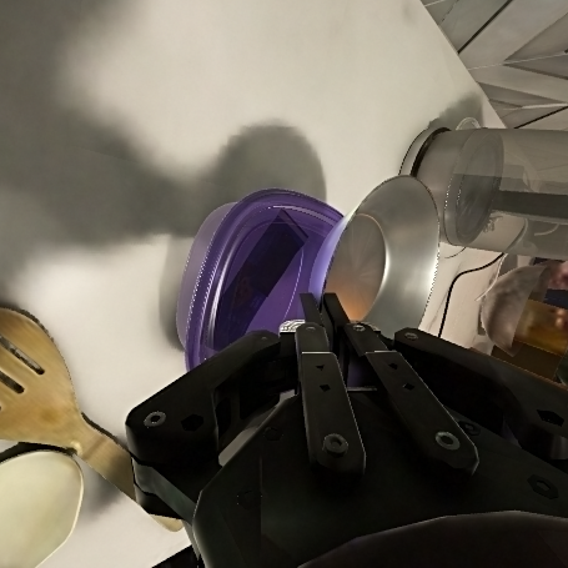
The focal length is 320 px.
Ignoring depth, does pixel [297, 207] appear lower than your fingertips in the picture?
no
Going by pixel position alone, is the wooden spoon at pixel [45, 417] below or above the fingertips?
below
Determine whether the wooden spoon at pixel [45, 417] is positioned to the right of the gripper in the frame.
no
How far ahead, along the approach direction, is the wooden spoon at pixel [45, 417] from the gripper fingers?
approx. 18mm
